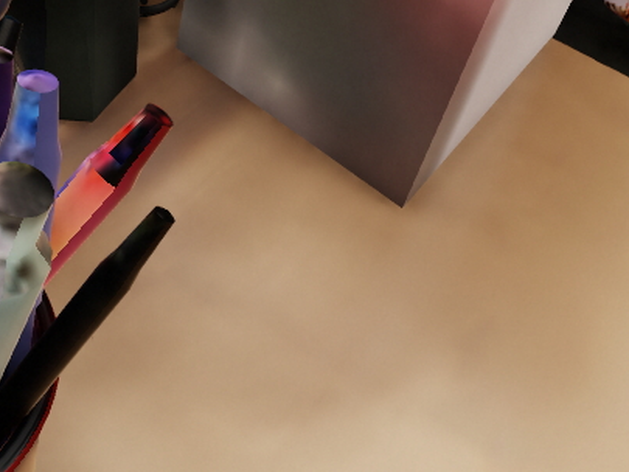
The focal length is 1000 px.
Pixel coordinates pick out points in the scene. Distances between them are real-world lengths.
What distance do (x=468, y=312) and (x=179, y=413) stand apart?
11.0cm

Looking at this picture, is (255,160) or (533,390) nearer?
(533,390)

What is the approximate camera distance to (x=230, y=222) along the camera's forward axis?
0.345m

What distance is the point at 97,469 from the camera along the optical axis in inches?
10.65

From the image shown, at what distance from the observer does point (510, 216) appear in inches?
15.08

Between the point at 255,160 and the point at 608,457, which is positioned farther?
the point at 255,160

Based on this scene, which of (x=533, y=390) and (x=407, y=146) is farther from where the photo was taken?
(x=407, y=146)

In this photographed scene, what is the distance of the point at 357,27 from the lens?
34.2 cm

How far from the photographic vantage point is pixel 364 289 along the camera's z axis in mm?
340

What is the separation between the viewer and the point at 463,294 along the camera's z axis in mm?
349

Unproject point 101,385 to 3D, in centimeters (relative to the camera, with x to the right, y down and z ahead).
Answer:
(-6.2, 4.4, 28.9)

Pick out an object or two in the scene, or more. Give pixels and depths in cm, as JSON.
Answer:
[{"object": "black pen", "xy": [64, 336], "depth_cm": 17.6}, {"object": "red pen", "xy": [118, 160], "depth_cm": 18.3}]

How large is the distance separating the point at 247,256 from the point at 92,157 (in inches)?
6.10

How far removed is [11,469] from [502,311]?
208 mm

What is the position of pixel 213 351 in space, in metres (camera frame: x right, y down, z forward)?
(-0.031, 0.036, 0.307)

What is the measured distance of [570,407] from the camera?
1.072 feet

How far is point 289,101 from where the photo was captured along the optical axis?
1.244ft

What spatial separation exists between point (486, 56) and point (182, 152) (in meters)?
0.113
